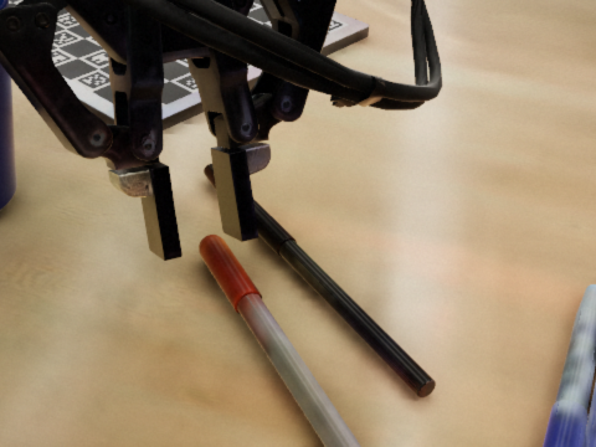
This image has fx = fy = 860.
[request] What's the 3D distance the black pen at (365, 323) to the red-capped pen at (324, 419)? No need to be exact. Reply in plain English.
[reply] 5cm
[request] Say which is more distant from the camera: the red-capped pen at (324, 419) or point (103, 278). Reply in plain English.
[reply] Probably point (103, 278).
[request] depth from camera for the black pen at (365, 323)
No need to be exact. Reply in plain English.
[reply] 33cm, roughly.
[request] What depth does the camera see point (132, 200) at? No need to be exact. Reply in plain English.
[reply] That's 41cm.
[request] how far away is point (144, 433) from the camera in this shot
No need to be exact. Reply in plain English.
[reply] 30cm.
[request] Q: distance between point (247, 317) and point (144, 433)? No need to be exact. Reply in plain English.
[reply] It's about 6cm.
